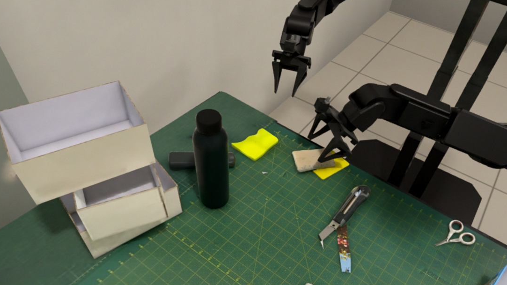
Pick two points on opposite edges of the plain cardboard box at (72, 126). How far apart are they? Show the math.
Real size: about 17.1 cm
Edge pixels: (63, 94), (90, 185)
Apparent size = sqrt((90 - 63)^2 + (185 - 94)^2) = 95 px
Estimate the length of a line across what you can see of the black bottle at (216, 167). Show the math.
Real size: about 6.8 cm
Edge pixels: (196, 168), (228, 167)
Apparent size = sqrt((228 - 196)^2 + (168 - 167)^2) = 32 px
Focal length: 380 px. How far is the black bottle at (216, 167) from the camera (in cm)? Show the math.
Distance = focal length * real size / apparent size = 380 * 6.8 / 32 = 80.8 cm
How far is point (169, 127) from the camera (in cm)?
104.5
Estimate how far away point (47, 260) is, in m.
0.764
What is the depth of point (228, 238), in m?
0.832
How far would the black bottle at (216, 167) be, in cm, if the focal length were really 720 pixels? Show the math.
Distance = focal length * real size / apparent size = 720 * 6.8 / 32 = 153.0 cm
